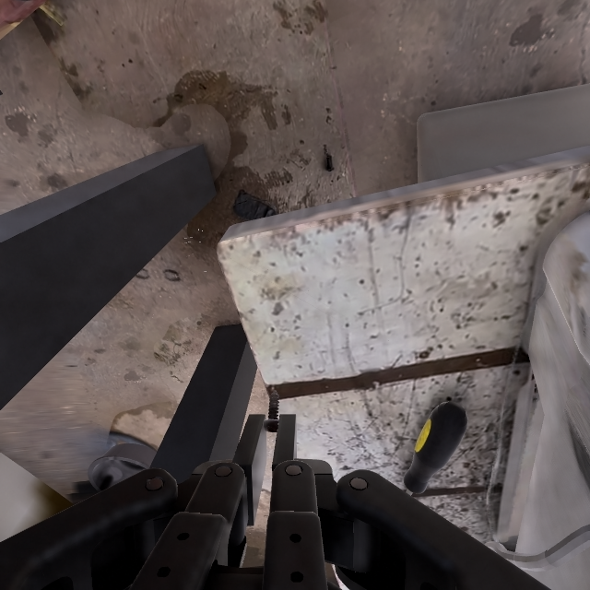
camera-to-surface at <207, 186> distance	95.5 centimetres.
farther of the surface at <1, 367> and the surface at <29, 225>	The surface at <29, 225>.
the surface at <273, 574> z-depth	6.9 centimetres.
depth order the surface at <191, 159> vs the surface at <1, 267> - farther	The surface at <191, 159>.
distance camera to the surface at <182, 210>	78.6 centimetres.
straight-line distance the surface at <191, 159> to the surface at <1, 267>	58.1 centimetres.
